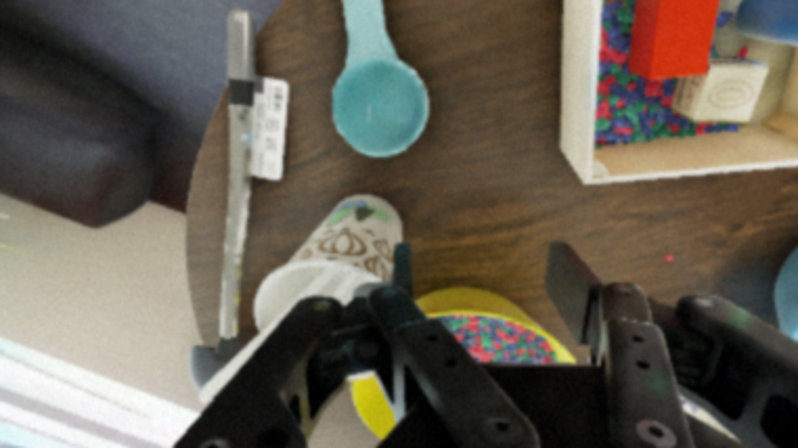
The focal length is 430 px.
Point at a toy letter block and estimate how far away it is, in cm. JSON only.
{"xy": [723, 88], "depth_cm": 22.7}
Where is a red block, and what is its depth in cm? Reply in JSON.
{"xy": [660, 34], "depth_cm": 21.7}
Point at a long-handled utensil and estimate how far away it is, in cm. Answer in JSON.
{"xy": [252, 107], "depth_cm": 29.2}
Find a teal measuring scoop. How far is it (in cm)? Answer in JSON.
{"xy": [392, 95], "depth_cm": 28.4}
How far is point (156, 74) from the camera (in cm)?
95.7
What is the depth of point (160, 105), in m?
0.994
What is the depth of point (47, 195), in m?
0.924
